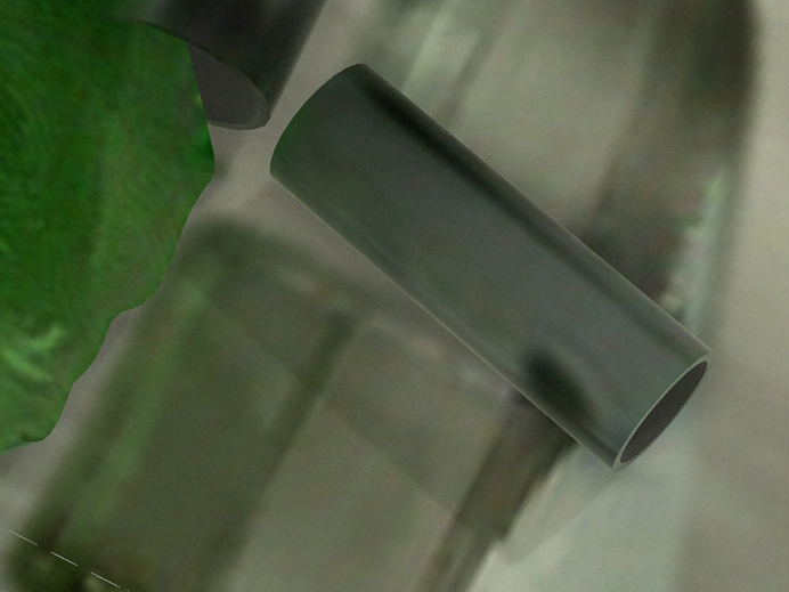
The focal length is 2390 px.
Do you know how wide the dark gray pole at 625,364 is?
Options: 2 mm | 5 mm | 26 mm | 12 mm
26 mm
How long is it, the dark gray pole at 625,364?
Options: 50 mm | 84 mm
84 mm
